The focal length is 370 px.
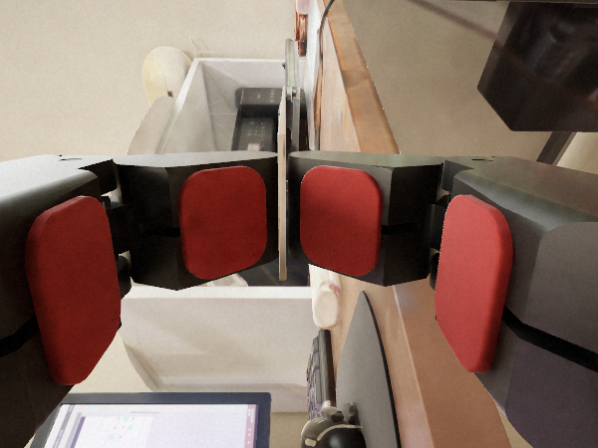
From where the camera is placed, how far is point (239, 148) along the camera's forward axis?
768mm

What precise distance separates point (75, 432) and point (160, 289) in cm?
29.0

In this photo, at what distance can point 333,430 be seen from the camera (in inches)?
9.13

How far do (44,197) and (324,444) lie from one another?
223mm

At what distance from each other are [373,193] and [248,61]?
84.5 cm

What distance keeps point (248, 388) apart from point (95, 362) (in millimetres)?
600

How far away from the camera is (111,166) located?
0.105m

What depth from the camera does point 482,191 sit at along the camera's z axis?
7.4 centimetres

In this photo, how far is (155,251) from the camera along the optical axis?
112mm

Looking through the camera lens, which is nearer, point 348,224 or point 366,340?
point 348,224

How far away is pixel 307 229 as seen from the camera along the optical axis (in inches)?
4.98

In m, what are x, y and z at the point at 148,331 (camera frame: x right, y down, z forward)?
(-0.191, 0.135, 0.469)

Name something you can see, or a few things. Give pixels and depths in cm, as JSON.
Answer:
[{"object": "white bottle", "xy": [328, 319], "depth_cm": 34.2}, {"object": "thin flat strip", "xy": [283, 236], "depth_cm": 12.4}]

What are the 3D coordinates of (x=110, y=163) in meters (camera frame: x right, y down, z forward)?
(-0.053, -0.017, 0.104)

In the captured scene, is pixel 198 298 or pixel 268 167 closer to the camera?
pixel 268 167

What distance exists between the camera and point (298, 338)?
49.1 centimetres

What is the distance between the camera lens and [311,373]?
16.91 inches

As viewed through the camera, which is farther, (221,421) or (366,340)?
(221,421)
